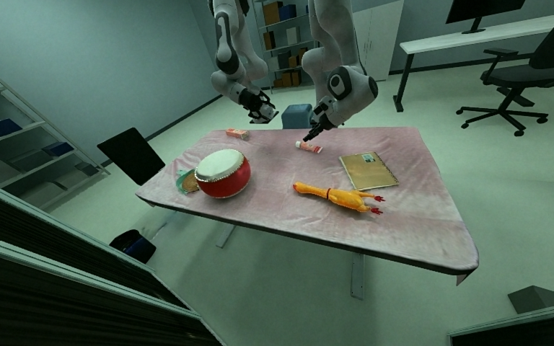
Measured in 3D, the distance from the brown spiral notebook at (x=357, y=171) to the yellow rubber chicken at (x=348, y=197) is 0.193 m.
Straight-line distance, the spot at (x=324, y=24) to the spot at (x=351, y=178): 0.553 m.
The spot at (x=223, y=160) sits 0.694 m from the camera.
Depth-wise, of the red drum at (x=230, y=165) and the spot at (x=461, y=233), the nearer is the spot at (x=461, y=233).
